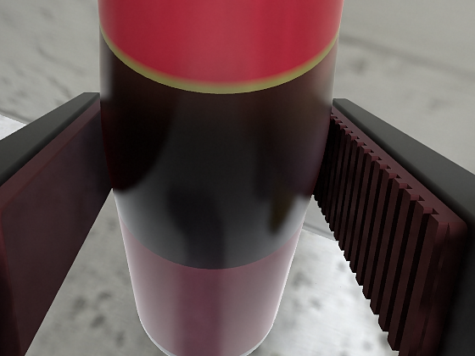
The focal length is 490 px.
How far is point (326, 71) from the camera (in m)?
0.08
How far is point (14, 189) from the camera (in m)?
0.06
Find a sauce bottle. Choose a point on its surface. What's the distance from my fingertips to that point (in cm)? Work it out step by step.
Where the fingertips would meet: at (213, 141), depth: about 12.3 cm
Sauce bottle: at (256, 86), depth: about 7.2 cm
Forward = object depth - fingertip depth = 7.2 - 12.3 = -5.1 cm
Right of the fingertips: about 0.5 cm
Down from the fingertips: about -0.2 cm
Distance = sqrt(forward^2 + right^2 + down^2) = sqrt((-5.1)^2 + 0.5^2 + (-0.2)^2) = 5.1 cm
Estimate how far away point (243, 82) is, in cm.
7.1
